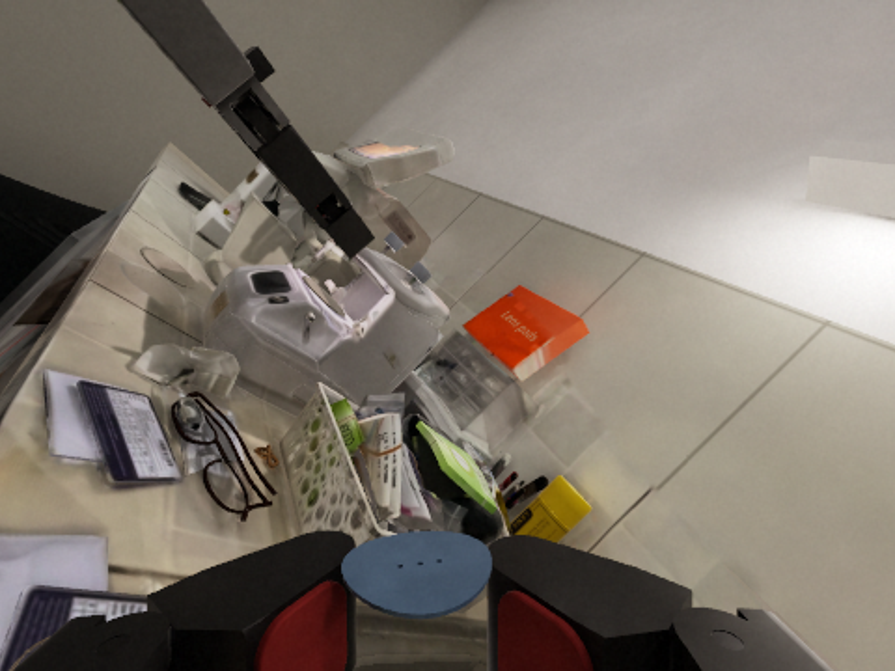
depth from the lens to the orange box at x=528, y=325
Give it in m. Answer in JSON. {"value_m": 0.725}
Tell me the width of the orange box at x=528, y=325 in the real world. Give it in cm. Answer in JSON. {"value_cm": 15.5}
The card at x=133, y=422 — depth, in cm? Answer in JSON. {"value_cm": 28.8}
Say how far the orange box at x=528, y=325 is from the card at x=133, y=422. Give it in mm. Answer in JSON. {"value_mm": 587}
